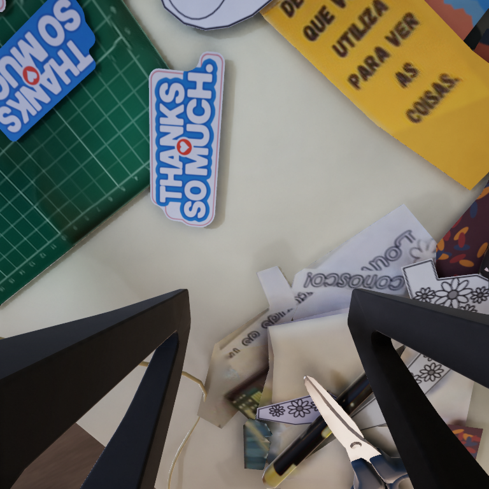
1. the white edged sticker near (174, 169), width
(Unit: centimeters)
3.8 cm.
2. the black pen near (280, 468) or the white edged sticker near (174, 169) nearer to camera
The white edged sticker.
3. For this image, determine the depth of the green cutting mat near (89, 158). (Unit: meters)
0.133 m.
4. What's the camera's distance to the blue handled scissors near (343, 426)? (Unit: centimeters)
16.4 cm.
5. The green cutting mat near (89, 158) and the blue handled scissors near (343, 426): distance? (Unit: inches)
9.2 in.
